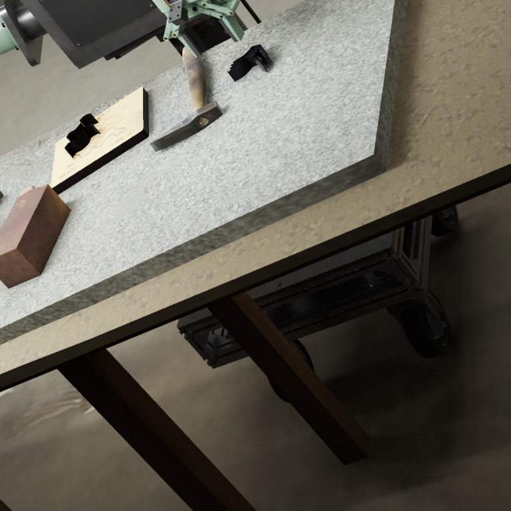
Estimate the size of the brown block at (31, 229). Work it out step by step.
True span ≈ 18.1 cm
Edges: (4, 283), (53, 189)
Span in pixels = sqrt((53 - 4)^2 + (283 - 189)^2) = 106 px
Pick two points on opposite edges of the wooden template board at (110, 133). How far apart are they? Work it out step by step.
True span ≈ 21.0 cm
Edges: (51, 172), (148, 109)
Span in pixels = sqrt((148 - 51)^2 + (172 - 109)^2) = 116 px
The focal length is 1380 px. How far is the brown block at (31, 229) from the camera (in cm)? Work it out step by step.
Depth = focal length * true span / span in pixels = 1380 * 18.1 / 106 = 235.6 cm
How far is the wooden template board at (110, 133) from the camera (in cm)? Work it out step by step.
Depth = focal length * true span / span in pixels = 1380 * 21.0 / 116 = 249.8 cm
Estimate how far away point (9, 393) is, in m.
4.011
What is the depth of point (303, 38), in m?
2.277
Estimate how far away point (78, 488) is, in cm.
343.5
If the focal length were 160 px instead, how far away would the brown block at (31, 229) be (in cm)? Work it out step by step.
Depth = focal length * true span / span in pixels = 160 * 18.1 / 106 = 27.3 cm
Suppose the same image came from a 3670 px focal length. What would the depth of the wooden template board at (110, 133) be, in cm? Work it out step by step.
Depth = focal length * true span / span in pixels = 3670 * 21.0 / 116 = 664.4 cm
